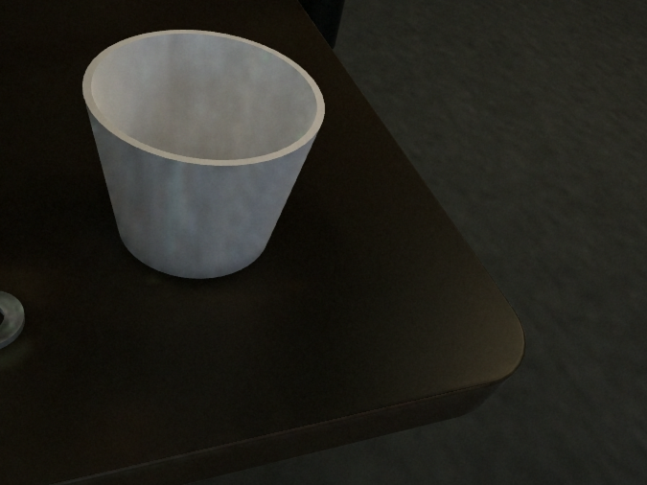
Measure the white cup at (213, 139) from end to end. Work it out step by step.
Real size ≈ 6.8 cm
Endpoints: (185, 29), (247, 266)
Apparent size = √((247 - 185)² + (266 - 29)²) = 245 px
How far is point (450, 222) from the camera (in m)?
0.233
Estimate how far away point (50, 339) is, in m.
0.174
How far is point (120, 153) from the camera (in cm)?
16.5
